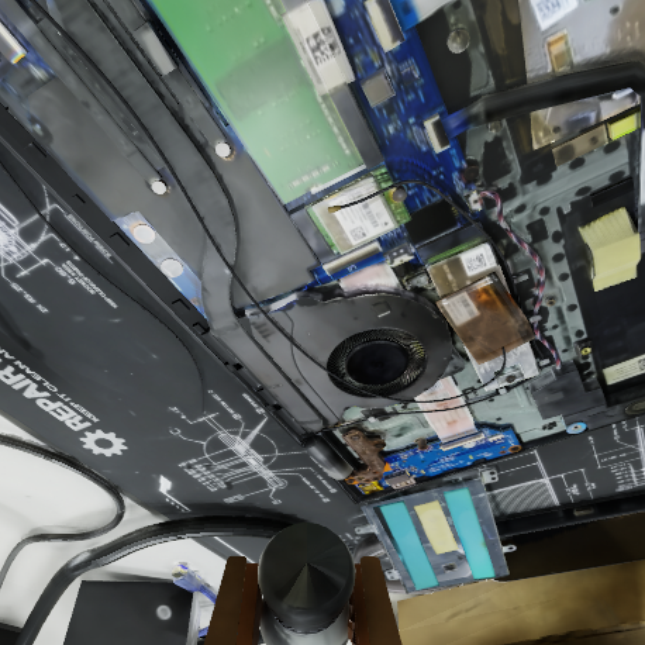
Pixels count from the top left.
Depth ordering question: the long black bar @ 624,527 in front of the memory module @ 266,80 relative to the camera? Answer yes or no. no
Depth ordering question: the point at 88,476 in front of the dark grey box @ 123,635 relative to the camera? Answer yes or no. yes
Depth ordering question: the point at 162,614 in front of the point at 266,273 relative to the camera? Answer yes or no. no
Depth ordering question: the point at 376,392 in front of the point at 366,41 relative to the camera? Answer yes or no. no
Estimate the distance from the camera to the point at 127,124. approx. 15.3 cm
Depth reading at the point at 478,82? approx. 15.5 cm
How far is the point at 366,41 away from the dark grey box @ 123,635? approx. 42.5 cm
